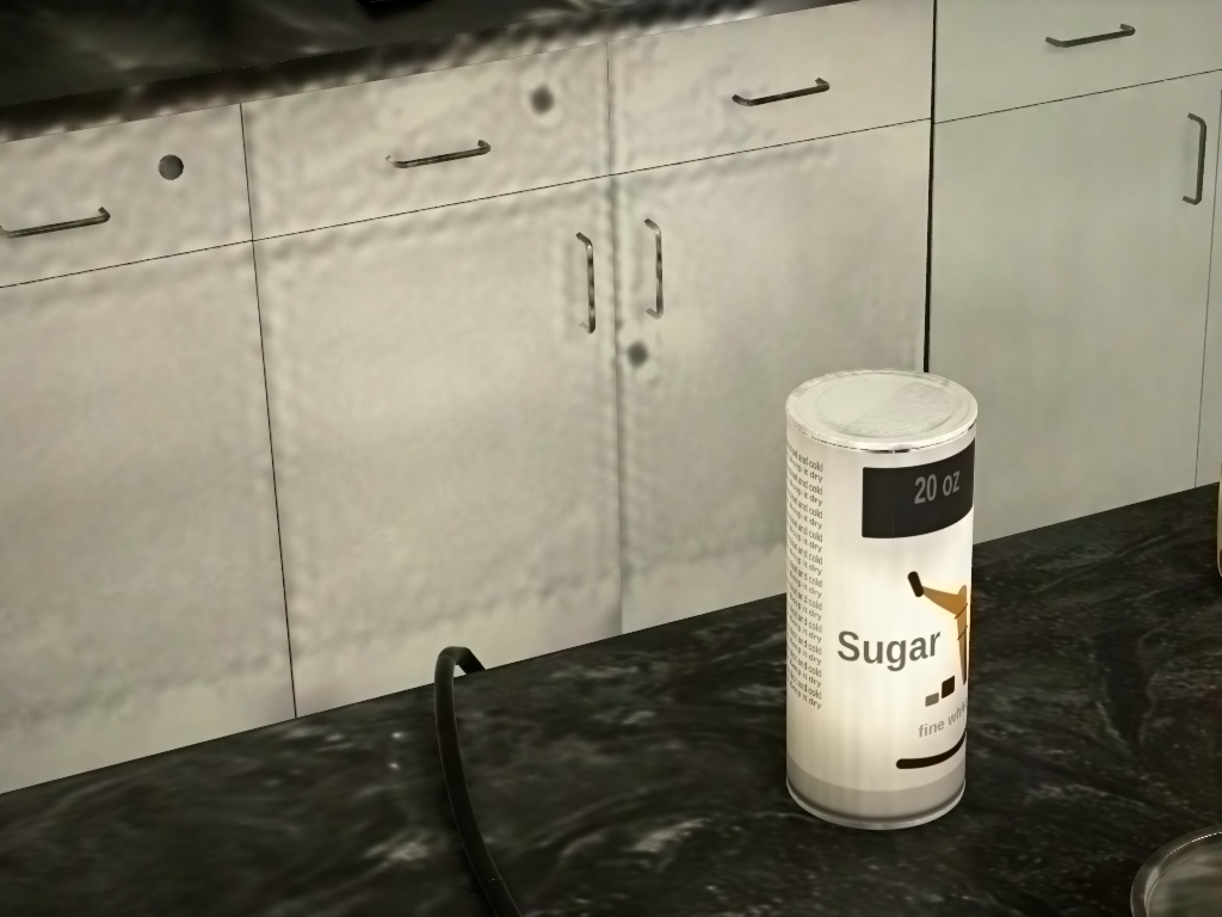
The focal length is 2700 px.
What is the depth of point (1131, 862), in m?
1.107
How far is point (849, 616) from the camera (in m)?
1.094
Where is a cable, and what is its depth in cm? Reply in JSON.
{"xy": [460, 794], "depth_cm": 114.6}
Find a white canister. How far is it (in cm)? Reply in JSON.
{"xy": [864, 645], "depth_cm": 109.7}
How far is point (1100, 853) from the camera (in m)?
1.114
